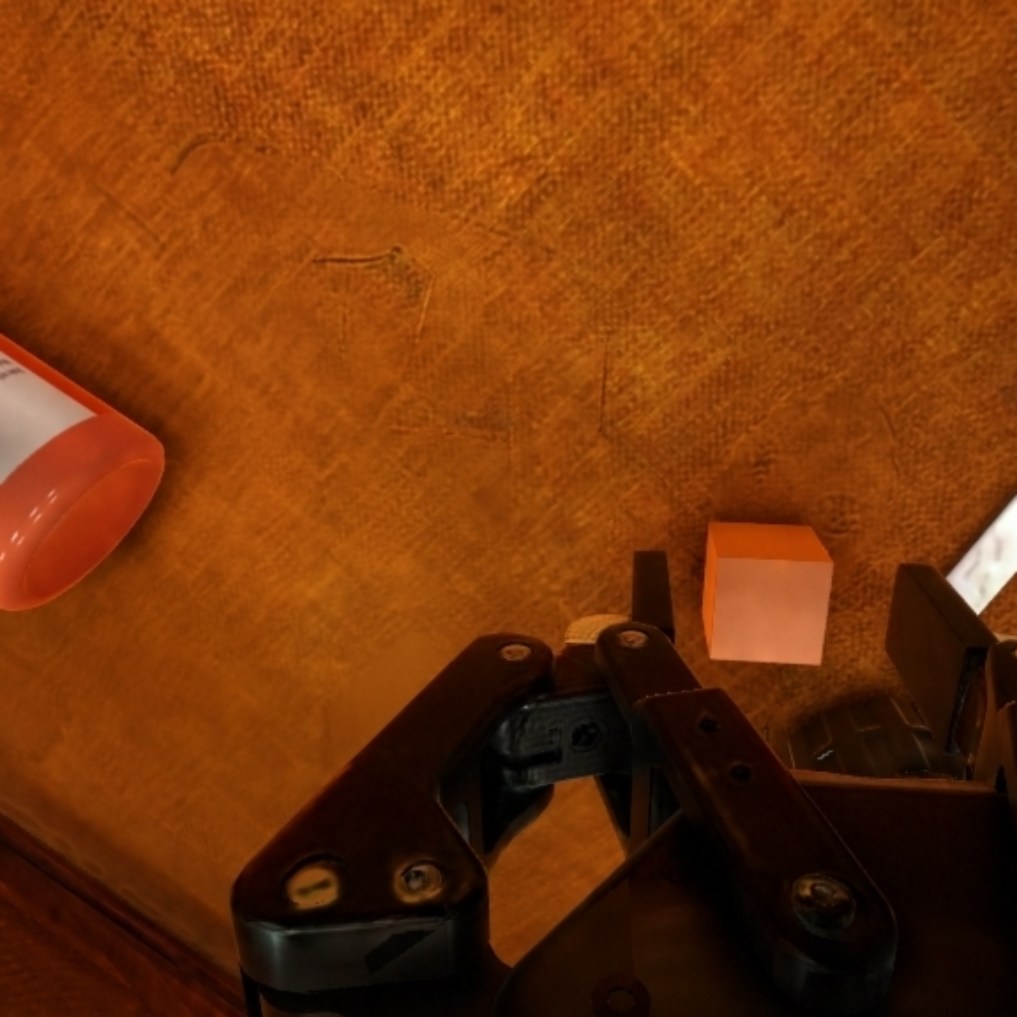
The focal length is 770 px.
the small orange cube - width (centimeters) ... 3
